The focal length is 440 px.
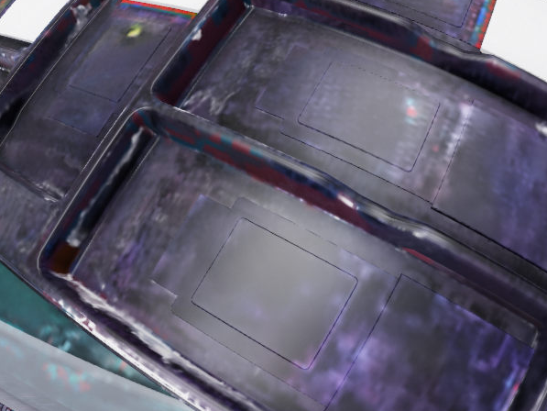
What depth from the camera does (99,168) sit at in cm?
12.9

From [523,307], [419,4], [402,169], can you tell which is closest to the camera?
[523,307]

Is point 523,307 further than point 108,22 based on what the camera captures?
No

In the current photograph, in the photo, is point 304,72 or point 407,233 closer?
point 407,233

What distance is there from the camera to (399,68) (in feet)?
0.467

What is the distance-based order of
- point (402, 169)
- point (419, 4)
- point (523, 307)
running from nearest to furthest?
point (523, 307)
point (402, 169)
point (419, 4)

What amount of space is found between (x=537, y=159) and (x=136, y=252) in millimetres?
131

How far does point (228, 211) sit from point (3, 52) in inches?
5.00

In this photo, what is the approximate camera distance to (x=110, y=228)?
13.5 cm

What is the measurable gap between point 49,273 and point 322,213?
8.5 centimetres

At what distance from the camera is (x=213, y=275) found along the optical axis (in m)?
0.123

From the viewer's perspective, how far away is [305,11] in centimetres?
15.2

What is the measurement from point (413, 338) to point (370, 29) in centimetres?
10.2

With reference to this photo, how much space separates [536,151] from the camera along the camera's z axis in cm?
12.4

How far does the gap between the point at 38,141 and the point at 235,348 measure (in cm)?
11.1

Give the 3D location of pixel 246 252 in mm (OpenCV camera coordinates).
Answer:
(-8, 13, 124)

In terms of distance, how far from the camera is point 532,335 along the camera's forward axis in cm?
10.7

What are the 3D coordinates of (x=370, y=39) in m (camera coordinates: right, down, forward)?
(0.036, -0.059, 0.147)

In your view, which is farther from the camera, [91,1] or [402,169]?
[91,1]

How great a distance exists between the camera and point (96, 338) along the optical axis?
4.78 inches

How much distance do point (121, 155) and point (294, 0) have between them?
0.275ft

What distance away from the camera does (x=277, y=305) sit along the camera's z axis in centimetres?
11.8

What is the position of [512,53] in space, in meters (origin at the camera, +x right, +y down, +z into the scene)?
(0.086, -0.055, 0.135)
